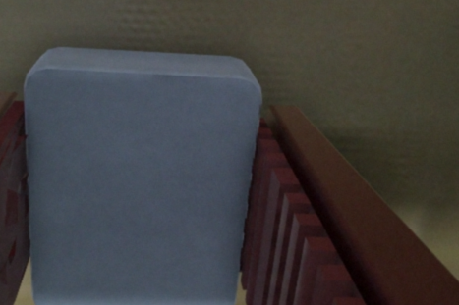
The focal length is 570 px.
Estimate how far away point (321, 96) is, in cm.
9.3
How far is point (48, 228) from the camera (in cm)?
7.2
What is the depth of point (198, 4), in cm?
8.7
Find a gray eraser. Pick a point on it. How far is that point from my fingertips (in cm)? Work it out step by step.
Where the fingertips would meet: at (140, 177), depth ~ 7.9 cm
Gray eraser: at (176, 122), depth ~ 6.7 cm
Ahead = object depth - fingertip depth = 6.7 - 7.9 = -1.2 cm
Right of the fingertips ~ 0.5 cm
Down from the fingertips ~ -0.7 cm
Distance = sqrt(ahead**2 + right**2 + down**2) = sqrt((-1.2)**2 + 0.5**2 + (-0.7)**2) = 1.5 cm
